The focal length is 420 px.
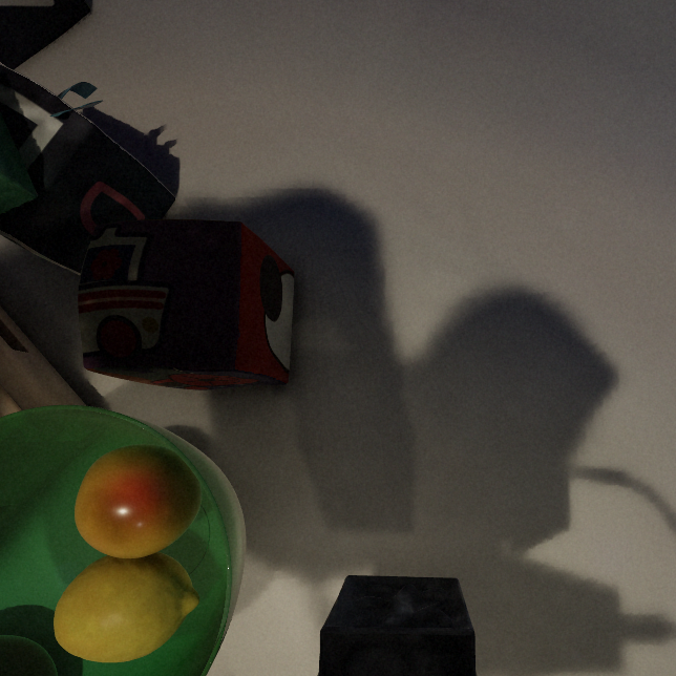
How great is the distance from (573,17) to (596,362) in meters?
0.27

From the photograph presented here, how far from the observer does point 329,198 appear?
1.007ft

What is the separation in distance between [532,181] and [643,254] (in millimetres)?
93

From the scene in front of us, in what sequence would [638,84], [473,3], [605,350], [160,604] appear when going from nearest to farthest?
[160,604] → [605,350] → [638,84] → [473,3]

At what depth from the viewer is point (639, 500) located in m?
0.22

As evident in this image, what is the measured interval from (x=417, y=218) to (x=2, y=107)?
228mm

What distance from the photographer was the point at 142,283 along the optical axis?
0.714 ft

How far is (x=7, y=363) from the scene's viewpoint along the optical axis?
0.914 ft

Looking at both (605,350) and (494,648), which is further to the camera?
(605,350)

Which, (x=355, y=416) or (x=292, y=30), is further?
(x=292, y=30)

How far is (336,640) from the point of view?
140 mm

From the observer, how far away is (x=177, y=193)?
0.33m

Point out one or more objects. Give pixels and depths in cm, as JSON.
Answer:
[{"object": "yellow fruit", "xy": [157, 587], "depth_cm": 22.6}, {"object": "black white block", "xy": [64, 153], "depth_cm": 24.9}, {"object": "peach", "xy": [160, 495], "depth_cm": 22.5}, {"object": "picture block", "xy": [210, 290], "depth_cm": 21.4}, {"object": "grey block", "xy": [409, 649], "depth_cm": 13.7}]

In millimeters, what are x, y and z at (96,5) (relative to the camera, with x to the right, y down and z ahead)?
(-172, -247, 376)

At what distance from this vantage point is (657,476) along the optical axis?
225 mm

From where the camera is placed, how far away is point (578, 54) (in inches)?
11.76

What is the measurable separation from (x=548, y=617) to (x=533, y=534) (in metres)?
0.05

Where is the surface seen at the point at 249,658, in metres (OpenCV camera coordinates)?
(-0.049, 0.193, 0.249)
